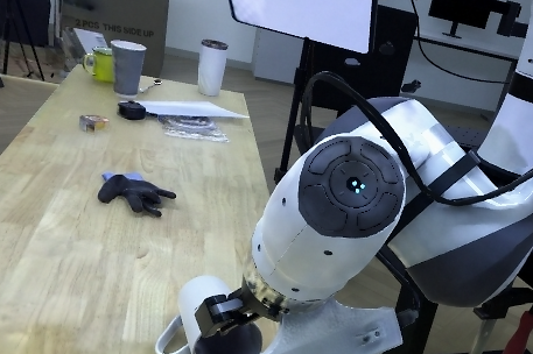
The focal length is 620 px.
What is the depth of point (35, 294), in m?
0.803
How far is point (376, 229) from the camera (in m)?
0.395
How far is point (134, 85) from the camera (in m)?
1.694
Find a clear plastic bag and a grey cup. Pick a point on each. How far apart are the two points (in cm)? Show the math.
Clear plastic bag: pixel (182, 128), depth: about 154.2 cm
Grey cup: pixel (128, 79), depth: about 167.3 cm
Gap in the image plane: about 24.4 cm
Depth gap = 167.3 - 154.2 = 13.1 cm
Distance = sqrt(gap in the image plane^2 + depth gap^2) = sqrt(24.4^2 + 13.1^2) = 27.7 cm
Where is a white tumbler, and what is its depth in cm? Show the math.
Location: (209, 71)
Opposite edges: (207, 95), (215, 41)
Span in the image = sqrt((215 - 207)^2 + (95 - 41)^2) = 55 px
Physical span: about 16.8 cm
Distance from the camera = focal length * physical span / span in the image = 620 * 16.8 / 55 = 189.4 cm
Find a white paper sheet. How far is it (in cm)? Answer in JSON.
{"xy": [205, 107], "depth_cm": 173.7}
